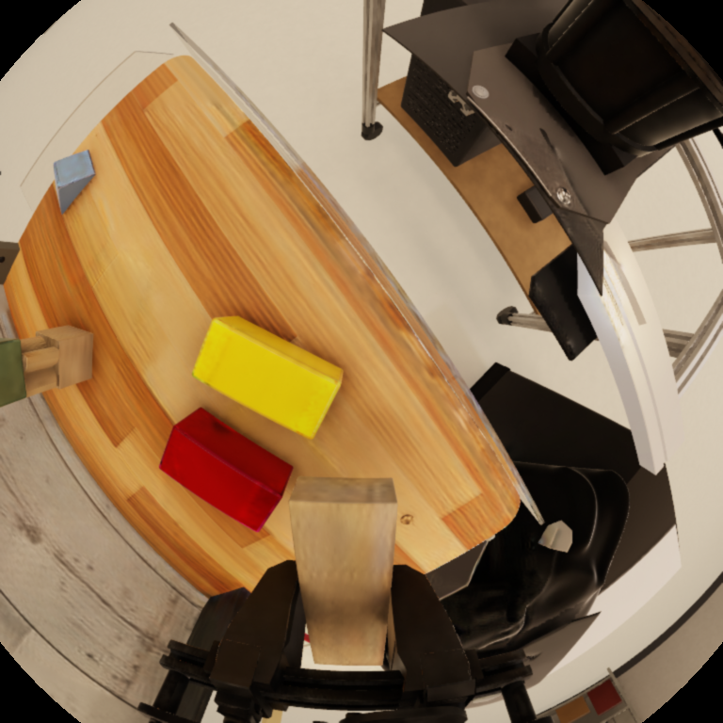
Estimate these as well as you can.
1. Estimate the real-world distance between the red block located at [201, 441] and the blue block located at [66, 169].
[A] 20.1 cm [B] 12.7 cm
A
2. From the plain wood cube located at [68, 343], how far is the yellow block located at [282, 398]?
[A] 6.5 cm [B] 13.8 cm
B
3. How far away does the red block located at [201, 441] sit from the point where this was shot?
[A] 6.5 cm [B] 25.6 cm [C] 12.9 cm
C
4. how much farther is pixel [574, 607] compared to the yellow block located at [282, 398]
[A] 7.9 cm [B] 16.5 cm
A
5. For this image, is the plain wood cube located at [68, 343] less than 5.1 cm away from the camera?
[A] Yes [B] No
B
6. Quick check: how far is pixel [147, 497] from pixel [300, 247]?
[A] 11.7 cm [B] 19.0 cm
B
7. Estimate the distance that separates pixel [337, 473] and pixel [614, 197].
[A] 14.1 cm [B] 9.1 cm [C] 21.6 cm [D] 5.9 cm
C
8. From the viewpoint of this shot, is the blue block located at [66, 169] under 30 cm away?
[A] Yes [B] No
A
